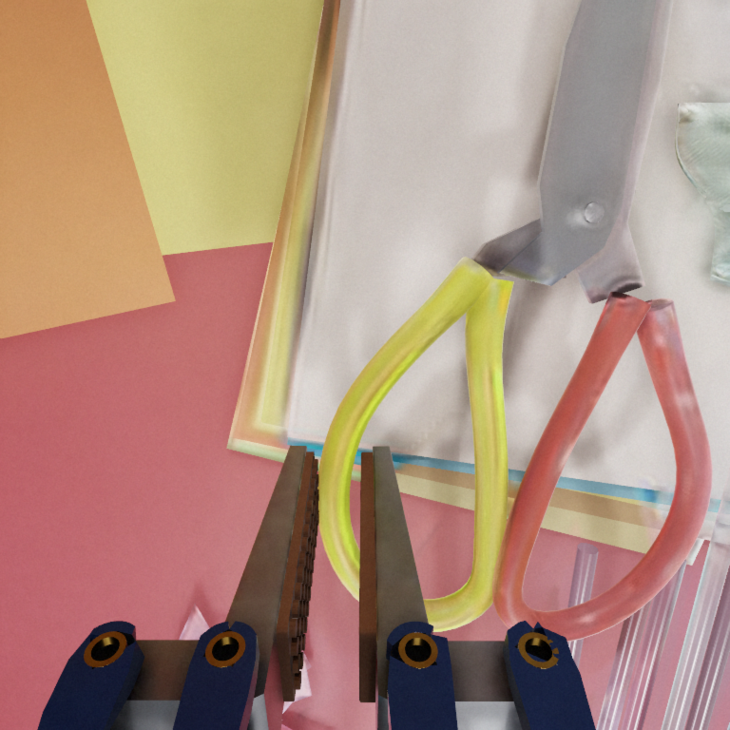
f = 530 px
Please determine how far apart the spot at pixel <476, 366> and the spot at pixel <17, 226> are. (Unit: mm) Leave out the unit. 143
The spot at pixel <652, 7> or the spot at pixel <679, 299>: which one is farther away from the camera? spot at pixel <679, 299>
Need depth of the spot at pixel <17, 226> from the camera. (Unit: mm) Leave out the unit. 161
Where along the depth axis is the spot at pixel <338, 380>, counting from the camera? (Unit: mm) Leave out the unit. 174
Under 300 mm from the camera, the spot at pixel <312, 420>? Yes.
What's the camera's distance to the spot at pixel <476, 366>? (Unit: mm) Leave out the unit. 137
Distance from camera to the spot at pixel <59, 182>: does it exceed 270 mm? No.
